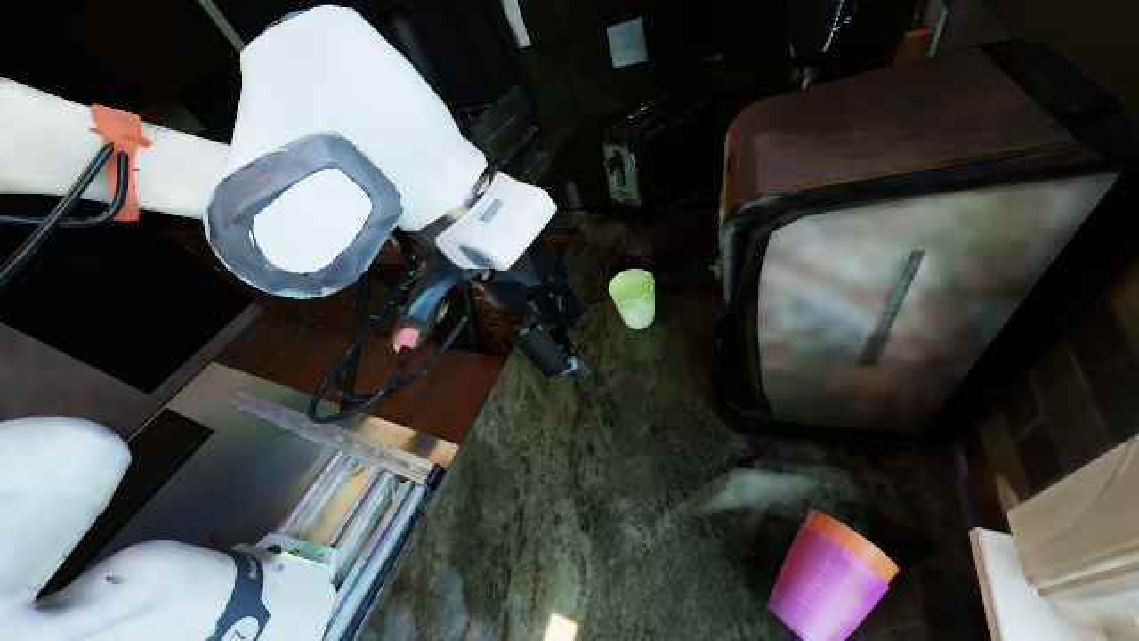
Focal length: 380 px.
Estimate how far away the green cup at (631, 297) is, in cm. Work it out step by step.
True span: about 10.1 cm
Endpoints: (631, 269), (631, 327)
Span in pixels = 327 - 269 = 58 px
Depth = focal length * true span / span in pixels = 380 * 10.1 / 58 = 66.2 cm
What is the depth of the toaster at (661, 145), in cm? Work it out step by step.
True span: about 24.0 cm
Endpoints: (642, 106), (690, 203)
Span in pixels = sqrt((690 - 642)^2 + (203 - 106)^2) = 108 px
Depth = focal length * true span / span in pixels = 380 * 24.0 / 108 = 84.4 cm
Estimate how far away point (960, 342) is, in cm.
31.3
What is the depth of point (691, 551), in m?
0.443
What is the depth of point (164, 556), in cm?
39.0
